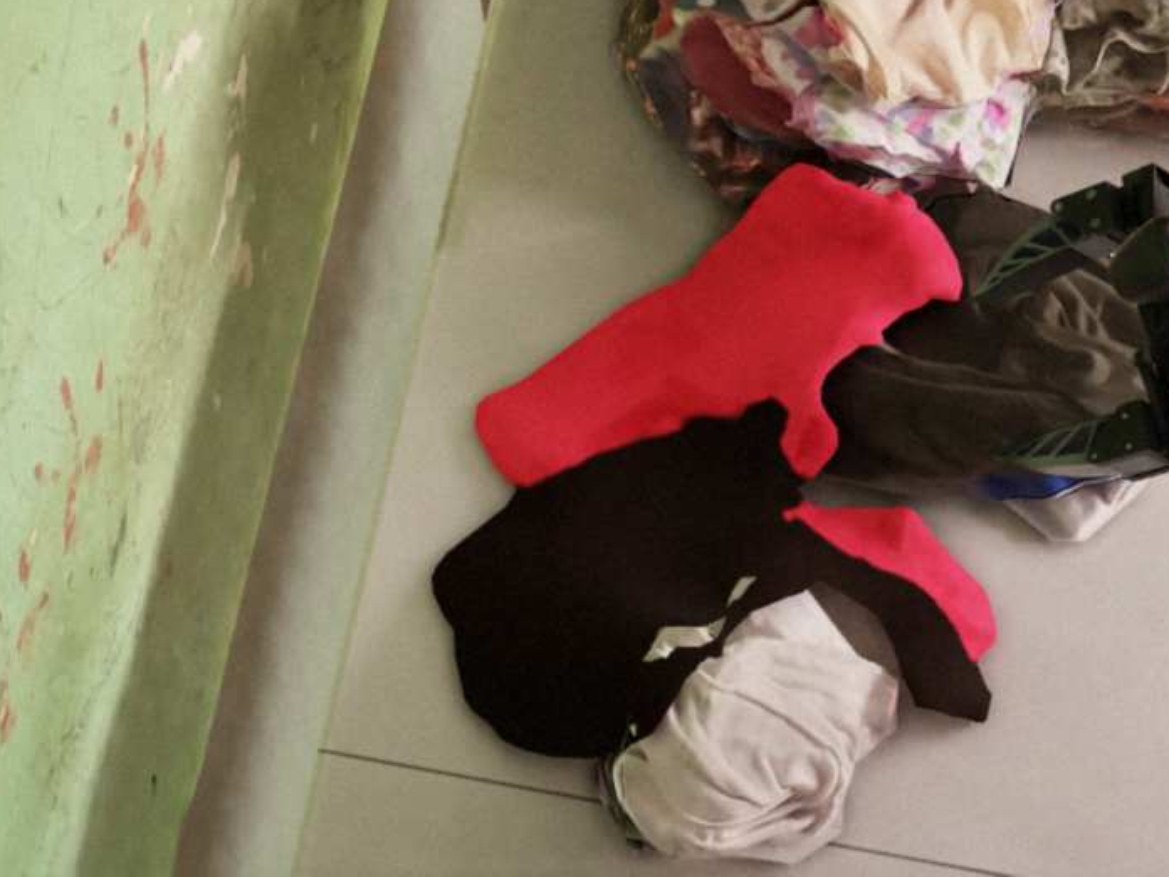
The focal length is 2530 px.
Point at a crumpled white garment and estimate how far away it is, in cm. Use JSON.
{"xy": [768, 735], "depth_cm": 128.3}
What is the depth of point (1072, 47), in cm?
143.4
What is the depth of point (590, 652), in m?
1.321
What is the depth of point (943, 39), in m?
1.355
